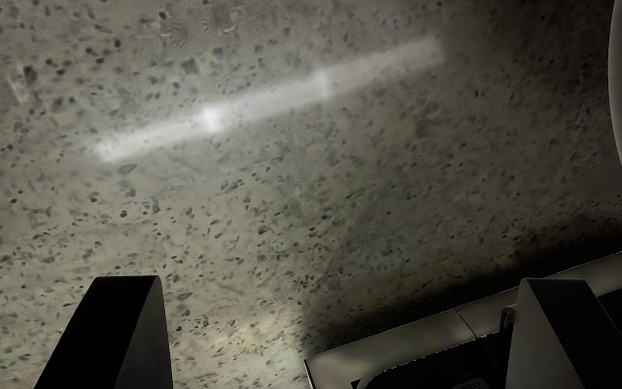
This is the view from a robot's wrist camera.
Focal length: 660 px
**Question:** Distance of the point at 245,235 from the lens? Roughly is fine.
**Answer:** The camera is 13 inches from the point at 245,235.

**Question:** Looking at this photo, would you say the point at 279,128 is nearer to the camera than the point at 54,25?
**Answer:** No.

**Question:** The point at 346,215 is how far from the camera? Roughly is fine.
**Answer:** Roughly 13 inches from the viewpoint.

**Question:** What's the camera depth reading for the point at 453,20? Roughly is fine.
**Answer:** Maybe 11 inches.

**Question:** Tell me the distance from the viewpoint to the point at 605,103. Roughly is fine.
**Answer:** I'd say 13 inches.

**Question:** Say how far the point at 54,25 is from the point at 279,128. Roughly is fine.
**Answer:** ~4 inches

